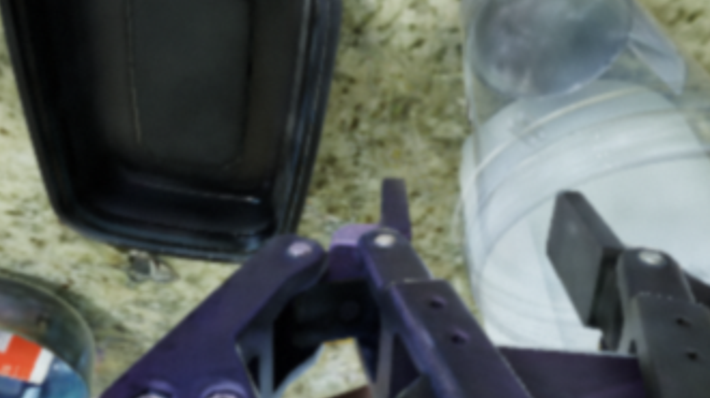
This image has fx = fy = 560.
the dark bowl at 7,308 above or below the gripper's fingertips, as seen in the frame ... below
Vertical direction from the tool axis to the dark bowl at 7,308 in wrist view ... down
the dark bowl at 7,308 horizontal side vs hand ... left
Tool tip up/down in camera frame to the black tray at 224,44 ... up
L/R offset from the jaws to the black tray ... 11.2 centimeters left
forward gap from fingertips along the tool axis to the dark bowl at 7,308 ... 17.6 centimeters
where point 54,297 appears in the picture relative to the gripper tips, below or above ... below
